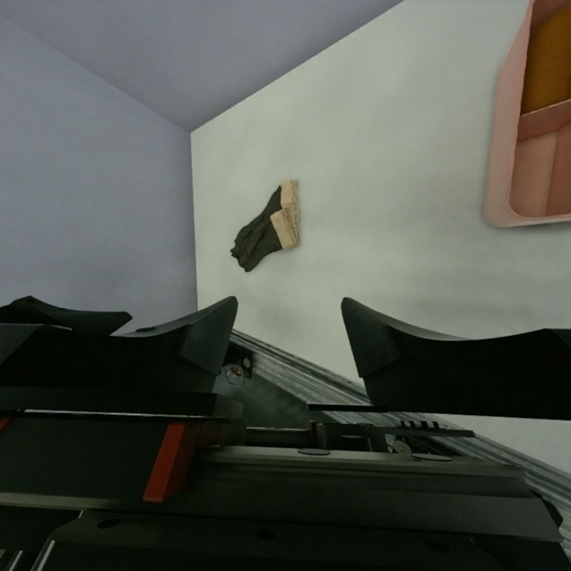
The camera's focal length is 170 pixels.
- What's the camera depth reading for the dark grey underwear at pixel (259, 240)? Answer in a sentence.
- From the lens, the dark grey underwear is about 47.0 cm away.
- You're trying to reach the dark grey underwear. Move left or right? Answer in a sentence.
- Relative to the end effector, the dark grey underwear falls on the left.
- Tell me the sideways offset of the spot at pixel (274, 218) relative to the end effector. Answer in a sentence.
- The TCP must translate sideways to align with the spot at pixel (274, 218), by 3.9 cm to the left.
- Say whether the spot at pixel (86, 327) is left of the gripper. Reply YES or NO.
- YES.
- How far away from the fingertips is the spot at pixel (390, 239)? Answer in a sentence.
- The gap between the jaw tips and the spot at pixel (390, 239) is about 28.7 cm.
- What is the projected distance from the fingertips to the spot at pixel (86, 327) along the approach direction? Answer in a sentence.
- Measured along the approach axis, the fingertips are short of the spot at pixel (86, 327) by 1.4 cm.
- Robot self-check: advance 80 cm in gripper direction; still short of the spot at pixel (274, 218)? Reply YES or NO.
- NO.
